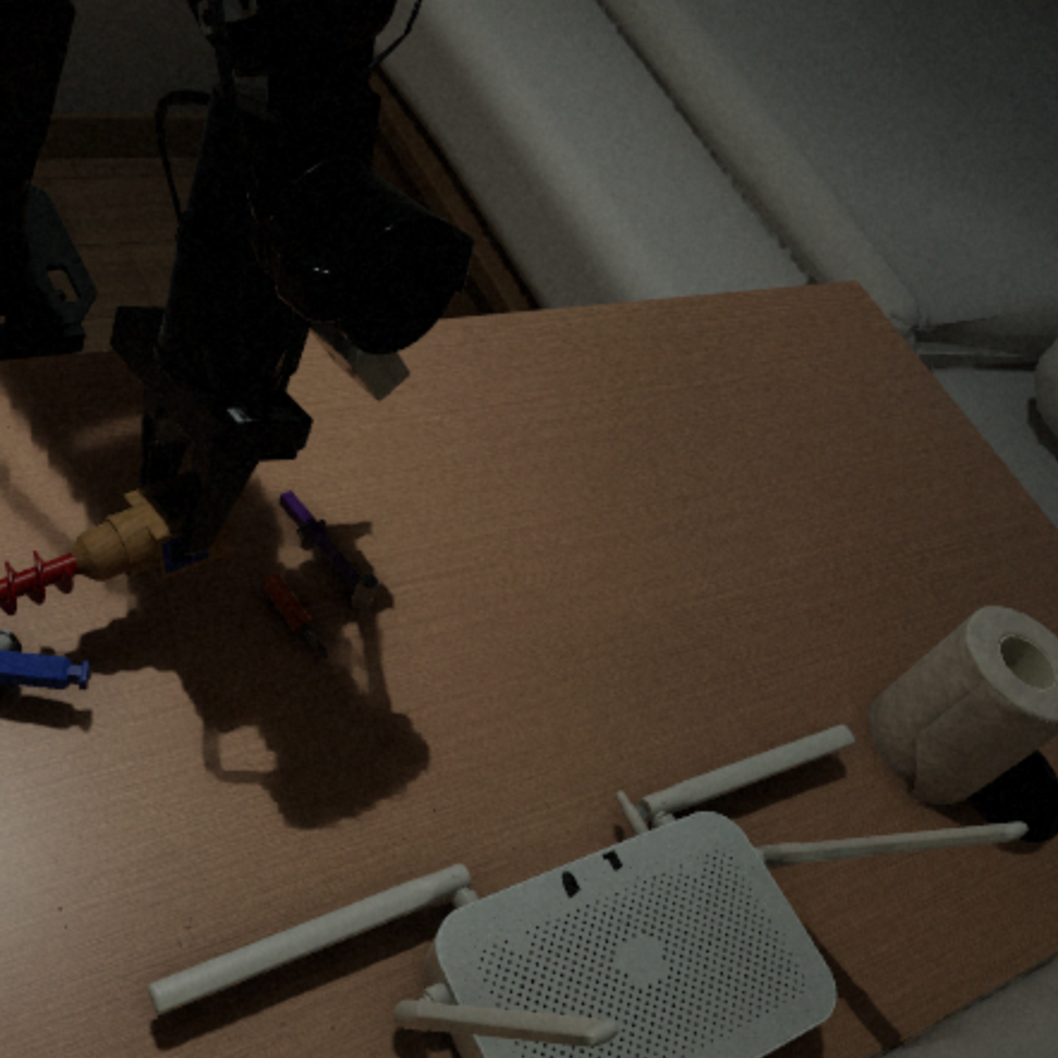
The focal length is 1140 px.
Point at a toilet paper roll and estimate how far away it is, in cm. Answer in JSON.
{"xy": [965, 736], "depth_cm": 66.9}
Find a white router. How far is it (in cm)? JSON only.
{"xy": [633, 963], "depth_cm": 55.2}
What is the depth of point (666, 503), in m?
0.79
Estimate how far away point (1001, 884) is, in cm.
69.9
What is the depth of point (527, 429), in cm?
79.0
